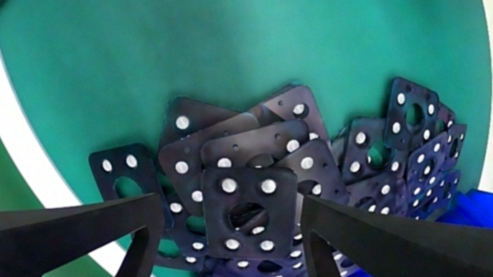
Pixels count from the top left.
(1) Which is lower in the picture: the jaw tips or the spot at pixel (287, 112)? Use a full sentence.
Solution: In the picture, the jaw tips appear lower than the spot at pixel (287, 112).
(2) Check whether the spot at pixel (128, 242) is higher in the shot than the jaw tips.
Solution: No.
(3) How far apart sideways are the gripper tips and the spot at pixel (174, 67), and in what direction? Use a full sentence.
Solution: To line the gripper up with the spot at pixel (174, 67), it needs to move 0.030 m to the left.
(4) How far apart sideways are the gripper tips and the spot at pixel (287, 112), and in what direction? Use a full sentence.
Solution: To line the gripper up with the spot at pixel (287, 112), it needs to move 0.027 m to the right.
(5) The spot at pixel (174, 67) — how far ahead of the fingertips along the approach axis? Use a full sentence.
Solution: Looking down the gripper's axis, the fingertips are behind the spot at pixel (174, 67) by 0.037 m.
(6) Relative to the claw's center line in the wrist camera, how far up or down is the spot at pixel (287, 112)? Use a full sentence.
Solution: On the wrist cam picture, the spot at pixel (287, 112) is away from where the fingers aim, vertically, by 0.031 m up.
